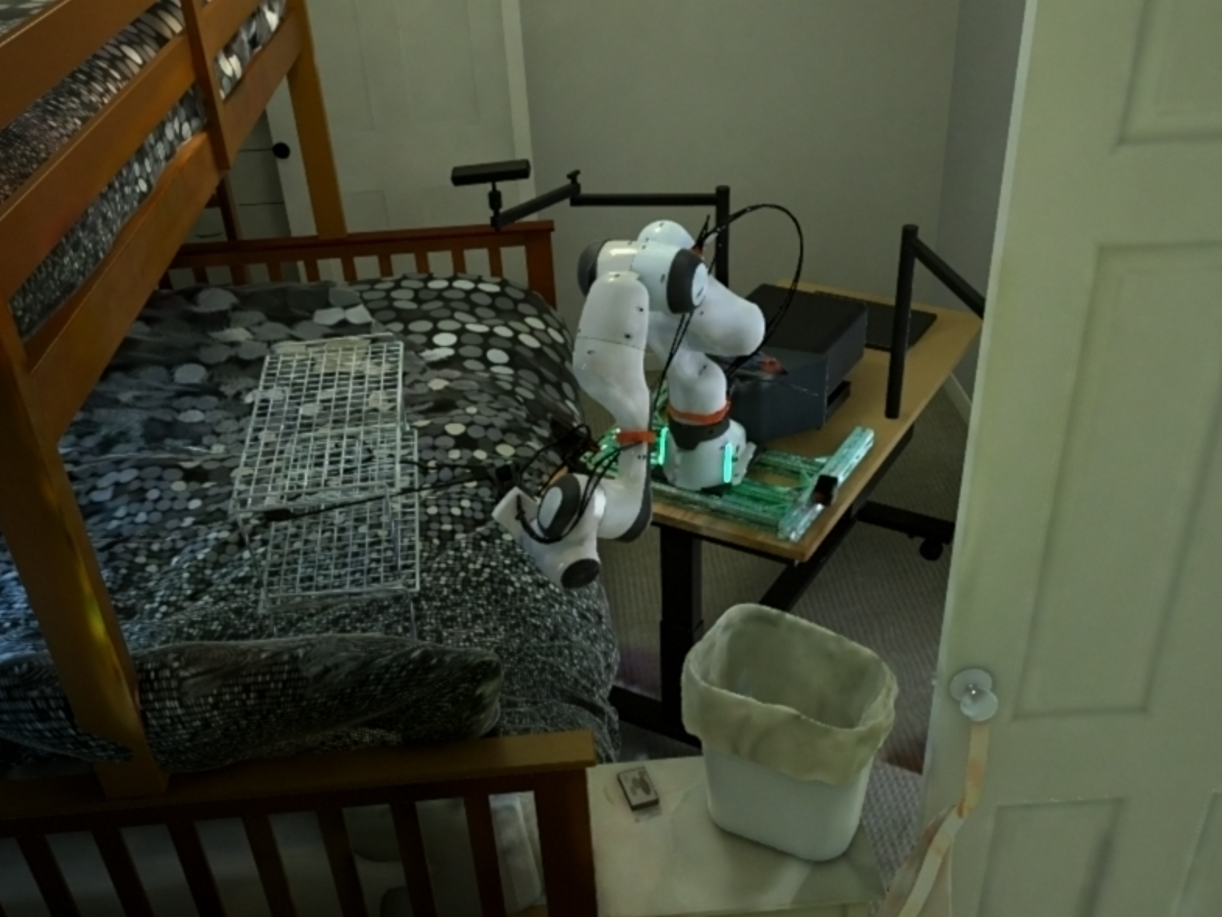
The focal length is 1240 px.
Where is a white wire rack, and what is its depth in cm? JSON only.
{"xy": [326, 603], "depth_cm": 195.4}
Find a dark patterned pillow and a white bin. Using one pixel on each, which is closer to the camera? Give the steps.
Dark patterned pillow: at (217, 727), depth ~ 159.2 cm
White bin: at (818, 707), depth ~ 180.5 cm
Comparison: 159.2 < 180.5
Closer: dark patterned pillow
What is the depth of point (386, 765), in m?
1.66
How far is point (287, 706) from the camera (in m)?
1.59
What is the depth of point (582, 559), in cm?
194.9
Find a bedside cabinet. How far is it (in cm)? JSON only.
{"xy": [712, 903], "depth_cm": 171.3}
